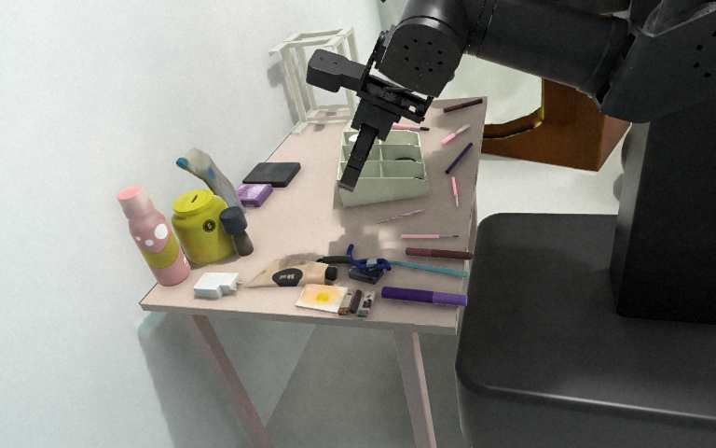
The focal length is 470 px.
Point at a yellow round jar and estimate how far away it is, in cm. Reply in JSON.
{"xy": [193, 206], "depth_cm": 80.9}
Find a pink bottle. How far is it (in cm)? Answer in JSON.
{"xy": [132, 203], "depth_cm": 73.3}
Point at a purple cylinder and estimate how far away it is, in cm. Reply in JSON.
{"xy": [396, 295], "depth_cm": 68.3}
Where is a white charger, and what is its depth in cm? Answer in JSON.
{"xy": [206, 285], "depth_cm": 77.5}
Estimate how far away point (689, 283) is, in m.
0.845
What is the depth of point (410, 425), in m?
1.180
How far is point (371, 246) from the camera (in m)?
0.810
